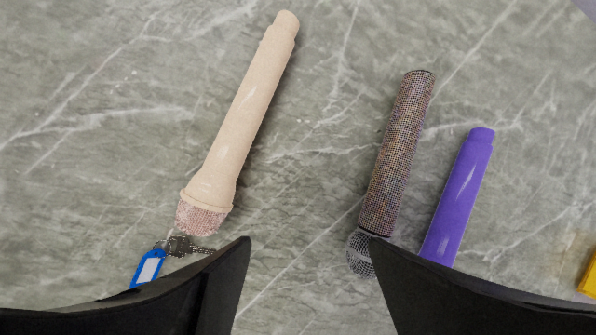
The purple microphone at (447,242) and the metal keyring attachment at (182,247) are 11.9 in apart.
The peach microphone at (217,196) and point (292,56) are 6.8 in apart.
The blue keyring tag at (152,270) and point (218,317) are 7.2 in apart.
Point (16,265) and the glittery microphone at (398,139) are 16.0 in apart.
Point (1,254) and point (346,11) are 17.2 in apart.
